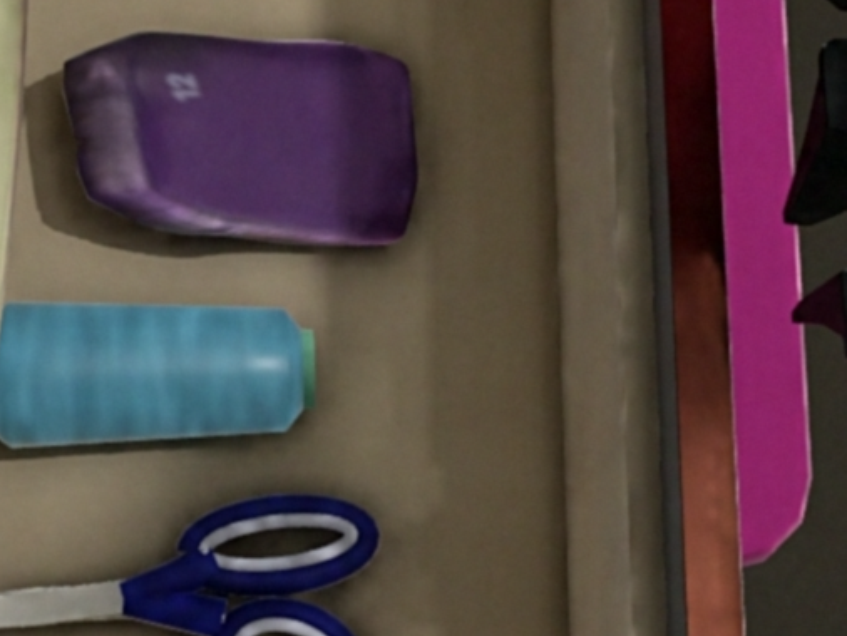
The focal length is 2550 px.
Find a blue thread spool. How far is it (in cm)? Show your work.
Location: (118, 360)
Edges: (148, 304), (148, 440)
Span in pixels = 440 - 304 = 136 px
Physical span ~ 4.8 cm
Distance from the camera = focal length * physical span / span in pixels = 2550 * 4.8 / 136 = 90.0 cm
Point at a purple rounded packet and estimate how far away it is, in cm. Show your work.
Location: (223, 146)
Edges: (72, 128), (416, 149)
Span in pixels = sqrt((416 - 72)**2 + (149 - 128)**2) = 345 px
Physical span ~ 12.7 cm
Distance from the camera = focal length * physical span / span in pixels = 2550 * 12.7 / 345 = 93.9 cm
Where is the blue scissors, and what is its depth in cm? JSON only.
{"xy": [174, 579], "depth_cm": 89.5}
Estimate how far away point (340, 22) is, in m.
0.963
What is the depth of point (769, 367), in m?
1.135
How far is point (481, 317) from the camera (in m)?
0.932
